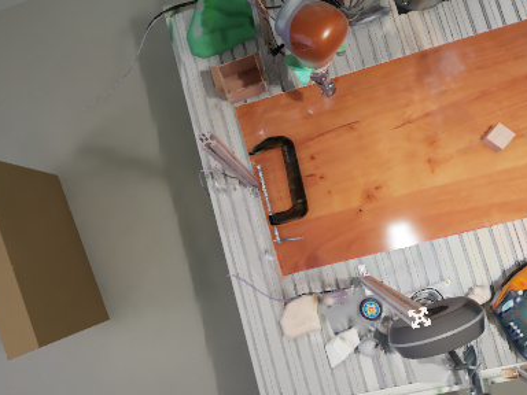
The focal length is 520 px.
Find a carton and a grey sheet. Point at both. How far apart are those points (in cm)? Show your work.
Carton: pixel (233, 82), depth ≈ 180.9 cm
Grey sheet: pixel (350, 313), depth ≈ 167.4 cm
Offset in the image plane ≈ 85.7 cm
Depth offset = 180.9 − 167.4 = 13.5 cm
Total distance = √(offset in the image plane² + depth offset²) = √(85.7² + 13.5²) = 86.8 cm
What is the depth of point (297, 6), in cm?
113.4
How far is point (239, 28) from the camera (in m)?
1.771
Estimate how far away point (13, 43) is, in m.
2.850
